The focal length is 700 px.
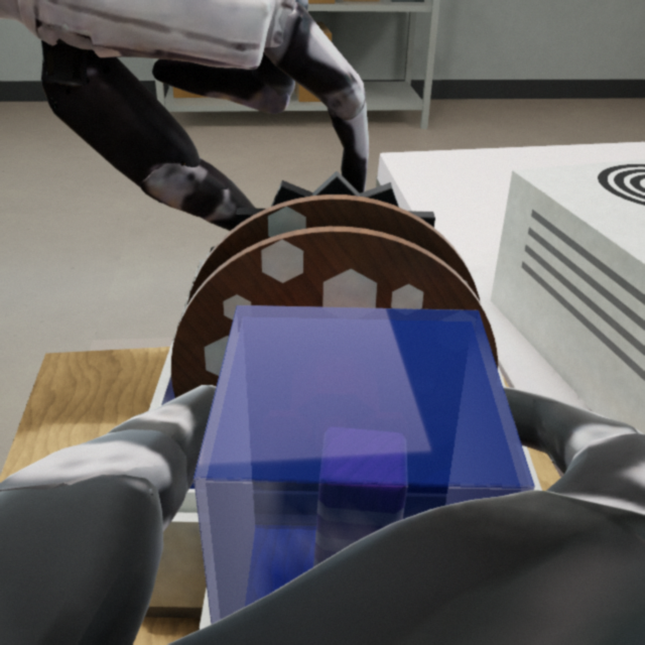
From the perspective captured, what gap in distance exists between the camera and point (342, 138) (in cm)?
27.0

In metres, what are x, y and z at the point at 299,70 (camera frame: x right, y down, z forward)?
(-0.008, -0.090, 0.250)

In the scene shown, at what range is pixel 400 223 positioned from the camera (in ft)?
0.79

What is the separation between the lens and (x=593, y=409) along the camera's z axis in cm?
33.3

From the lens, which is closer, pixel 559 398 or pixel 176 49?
pixel 176 49

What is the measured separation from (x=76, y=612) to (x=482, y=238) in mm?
453

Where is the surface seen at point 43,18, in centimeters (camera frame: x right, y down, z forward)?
(-9.5, -10.3, 23.8)

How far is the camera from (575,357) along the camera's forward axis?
13.45 inches

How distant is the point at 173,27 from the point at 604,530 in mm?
218

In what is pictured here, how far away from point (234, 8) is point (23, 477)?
0.18m

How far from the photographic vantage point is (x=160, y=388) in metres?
0.27

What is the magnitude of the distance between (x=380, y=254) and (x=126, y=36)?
0.378ft

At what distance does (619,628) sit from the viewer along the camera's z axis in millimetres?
60

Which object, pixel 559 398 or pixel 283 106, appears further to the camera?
pixel 559 398

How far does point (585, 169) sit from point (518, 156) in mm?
281

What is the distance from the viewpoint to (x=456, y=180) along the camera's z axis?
1.946ft

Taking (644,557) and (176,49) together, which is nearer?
(644,557)

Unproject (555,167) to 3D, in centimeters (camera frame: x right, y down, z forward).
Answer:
(12.7, -8.4, 38.2)

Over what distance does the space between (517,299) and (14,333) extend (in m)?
1.62

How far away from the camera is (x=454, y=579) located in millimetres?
59

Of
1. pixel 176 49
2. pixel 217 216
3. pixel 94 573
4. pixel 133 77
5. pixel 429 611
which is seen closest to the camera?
pixel 429 611

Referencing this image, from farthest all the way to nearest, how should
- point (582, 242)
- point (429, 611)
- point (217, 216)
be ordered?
point (582, 242) → point (217, 216) → point (429, 611)

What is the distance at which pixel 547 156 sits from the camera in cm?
65.0
